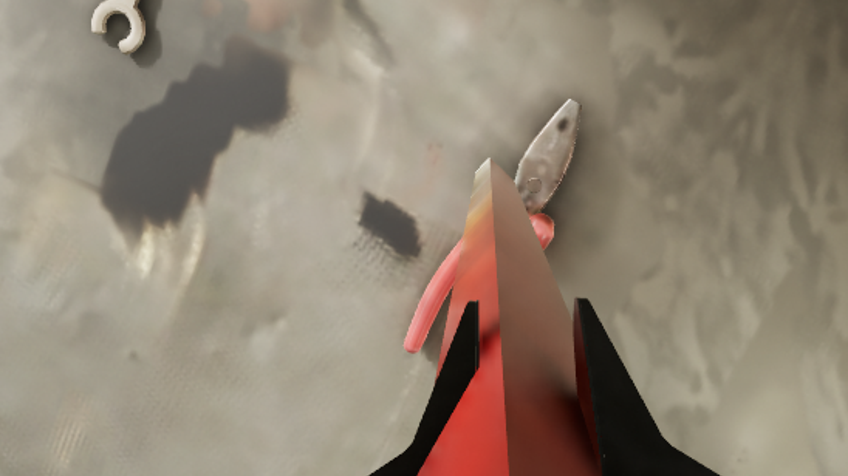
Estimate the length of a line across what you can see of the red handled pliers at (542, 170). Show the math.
Physical size ≈ 3.0 cm
Endpoints: (518, 165), (564, 176)
Size in pixels = sqrt((564 - 518)^2 + (176 - 165)^2) = 47 px
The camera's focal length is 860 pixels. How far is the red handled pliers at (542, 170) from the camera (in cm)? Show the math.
Distance = focal length * physical size / size in pixels = 860 * 3.0 / 47 = 54.9 cm
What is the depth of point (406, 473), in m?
0.09
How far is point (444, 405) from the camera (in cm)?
9.7
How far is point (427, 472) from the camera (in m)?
0.09
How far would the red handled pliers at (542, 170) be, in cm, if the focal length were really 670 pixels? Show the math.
Distance = focal length * physical size / size in pixels = 670 * 3.0 / 47 = 42.8 cm
